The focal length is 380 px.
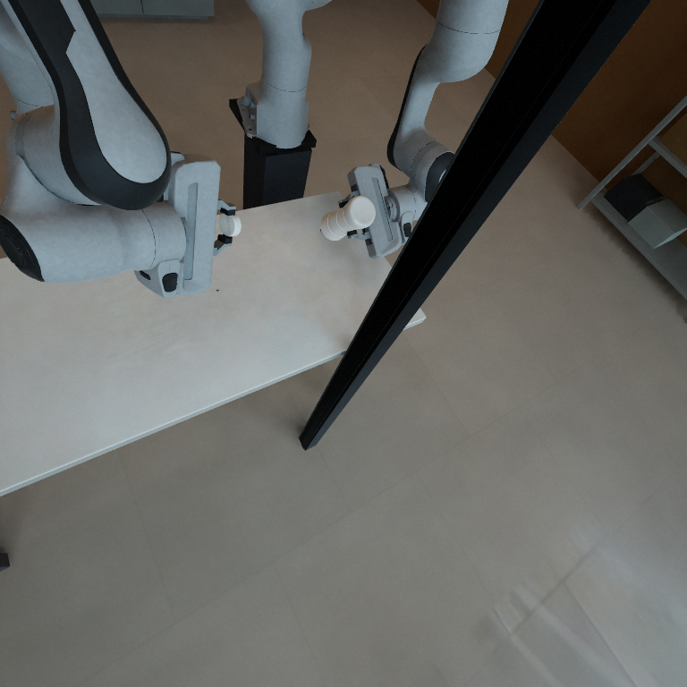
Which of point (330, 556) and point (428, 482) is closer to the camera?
point (330, 556)

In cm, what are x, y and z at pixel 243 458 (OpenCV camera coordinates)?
(-35.3, 40.6, 135.4)

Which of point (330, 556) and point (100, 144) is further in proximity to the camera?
point (330, 556)

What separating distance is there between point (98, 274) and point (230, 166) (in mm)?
1817

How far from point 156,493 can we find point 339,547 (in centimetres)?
62.8

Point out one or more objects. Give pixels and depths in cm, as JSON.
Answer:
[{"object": "white bottle", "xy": [360, 212], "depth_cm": 78.5}]

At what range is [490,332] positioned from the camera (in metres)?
1.91

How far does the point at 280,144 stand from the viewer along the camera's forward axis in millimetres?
1014

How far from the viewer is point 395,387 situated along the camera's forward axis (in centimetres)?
163.5

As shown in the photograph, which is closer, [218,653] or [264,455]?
[218,653]

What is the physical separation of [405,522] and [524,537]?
48.5cm

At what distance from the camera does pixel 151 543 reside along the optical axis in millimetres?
1175

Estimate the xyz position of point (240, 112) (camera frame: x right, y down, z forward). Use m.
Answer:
(-0.281, -0.628, 1.041)

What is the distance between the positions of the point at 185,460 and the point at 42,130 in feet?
3.79

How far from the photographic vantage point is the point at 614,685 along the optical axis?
4.272 ft

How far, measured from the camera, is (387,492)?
1.42 meters

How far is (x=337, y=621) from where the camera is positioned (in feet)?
3.93

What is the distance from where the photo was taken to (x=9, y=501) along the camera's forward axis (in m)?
1.14
